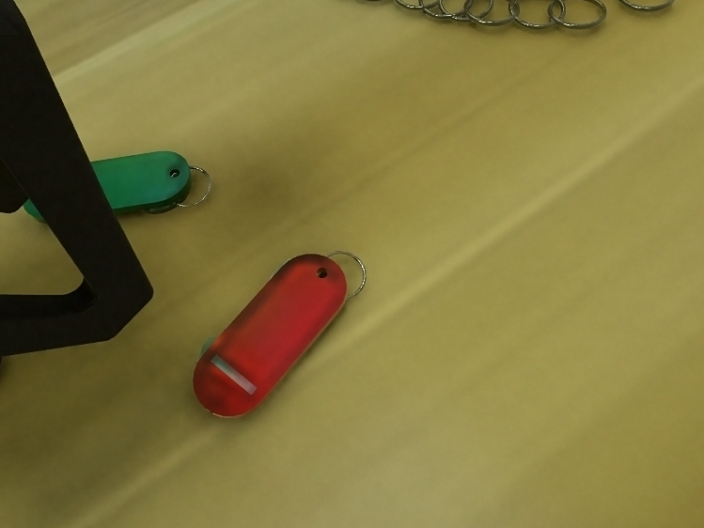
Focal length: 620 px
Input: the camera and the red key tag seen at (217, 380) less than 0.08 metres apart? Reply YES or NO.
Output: NO
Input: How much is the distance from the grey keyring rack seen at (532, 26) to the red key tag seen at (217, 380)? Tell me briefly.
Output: My estimate is 0.178 metres.
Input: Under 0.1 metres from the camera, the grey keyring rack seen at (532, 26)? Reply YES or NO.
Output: NO
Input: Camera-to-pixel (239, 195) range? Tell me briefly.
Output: It's roughly 0.216 metres from the lens.
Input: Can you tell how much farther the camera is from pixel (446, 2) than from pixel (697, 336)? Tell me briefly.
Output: Approximately 0.078 metres.
